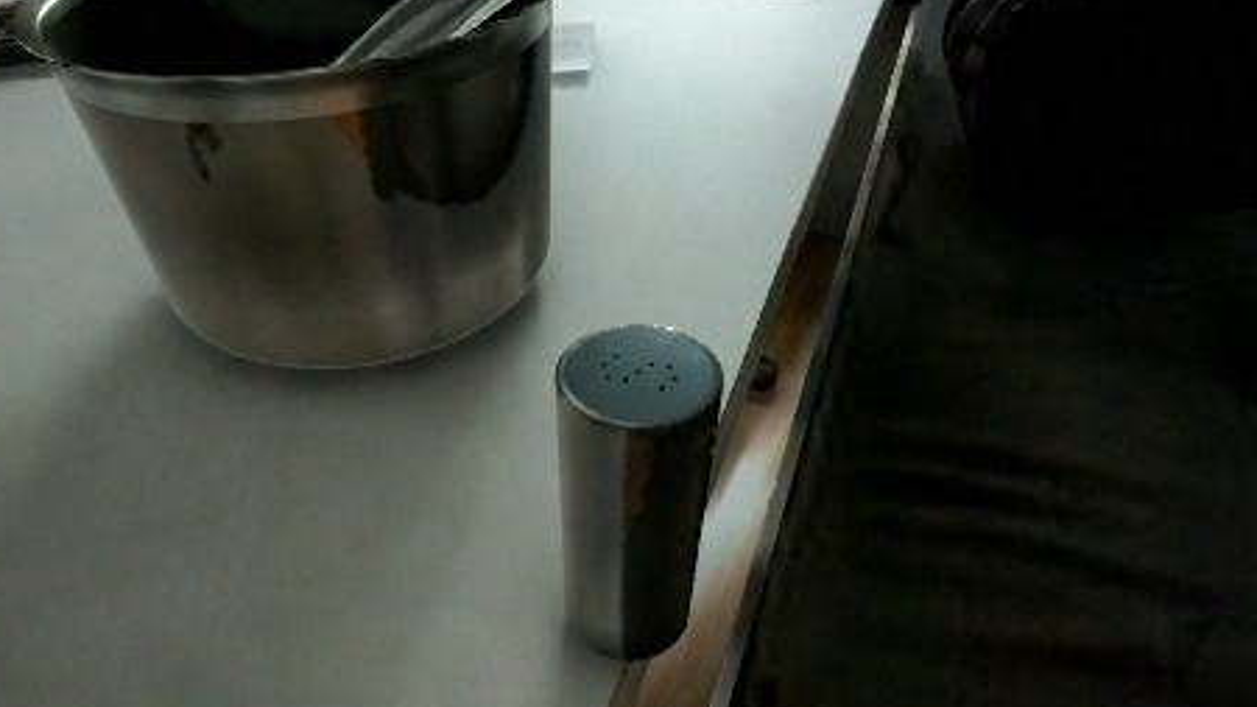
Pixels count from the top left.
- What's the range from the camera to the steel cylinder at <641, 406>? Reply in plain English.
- It's about 5.9 inches away.
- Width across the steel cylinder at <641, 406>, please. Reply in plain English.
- I'd put it at 1.2 inches.
